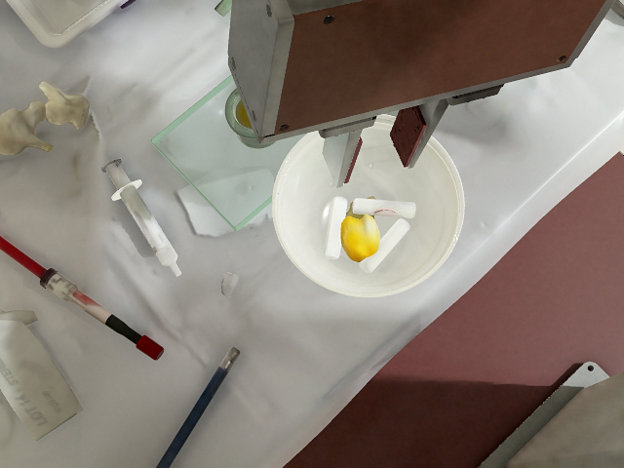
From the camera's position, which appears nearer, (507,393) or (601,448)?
(601,448)

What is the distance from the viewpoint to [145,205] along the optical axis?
0.595 m

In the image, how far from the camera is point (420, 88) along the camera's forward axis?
1.307ft

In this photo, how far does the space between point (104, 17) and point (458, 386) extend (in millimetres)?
582

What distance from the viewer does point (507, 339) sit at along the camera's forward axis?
3.383 feet

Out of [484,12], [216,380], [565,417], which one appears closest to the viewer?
[484,12]

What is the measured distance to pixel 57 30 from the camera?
0.635m

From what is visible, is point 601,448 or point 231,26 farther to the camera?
point 601,448

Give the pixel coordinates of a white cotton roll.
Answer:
[393,207]

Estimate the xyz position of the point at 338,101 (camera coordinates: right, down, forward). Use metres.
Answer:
(0.011, -0.054, 0.384)

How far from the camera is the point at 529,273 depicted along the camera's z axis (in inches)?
41.29

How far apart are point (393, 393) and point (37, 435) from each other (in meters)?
0.523

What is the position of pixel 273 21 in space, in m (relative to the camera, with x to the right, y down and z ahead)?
(-0.013, -0.073, 0.324)

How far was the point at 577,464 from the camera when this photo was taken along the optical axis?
64.9cm

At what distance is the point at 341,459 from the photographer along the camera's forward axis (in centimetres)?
100.7

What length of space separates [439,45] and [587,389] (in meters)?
0.671

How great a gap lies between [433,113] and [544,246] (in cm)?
64.2

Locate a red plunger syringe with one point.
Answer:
(84, 301)

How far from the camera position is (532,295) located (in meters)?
1.042

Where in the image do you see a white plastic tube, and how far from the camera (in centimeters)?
(136, 205), 59.1 centimeters
